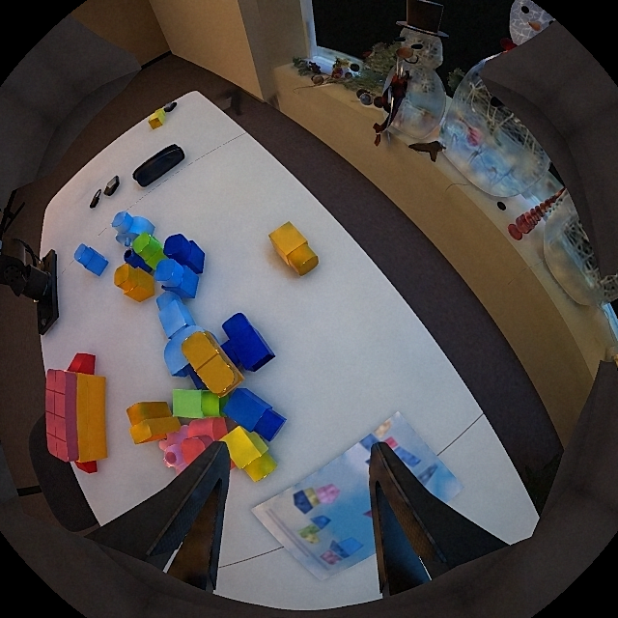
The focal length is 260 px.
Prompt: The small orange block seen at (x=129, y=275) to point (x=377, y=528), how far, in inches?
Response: 13.8

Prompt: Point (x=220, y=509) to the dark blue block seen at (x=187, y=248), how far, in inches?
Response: 11.4

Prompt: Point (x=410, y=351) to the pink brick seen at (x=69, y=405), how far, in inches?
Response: 17.1

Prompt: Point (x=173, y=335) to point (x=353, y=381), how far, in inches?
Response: 8.3

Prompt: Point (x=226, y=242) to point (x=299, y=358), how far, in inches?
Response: 7.4

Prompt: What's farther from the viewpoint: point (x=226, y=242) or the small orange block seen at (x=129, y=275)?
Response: point (x=226, y=242)

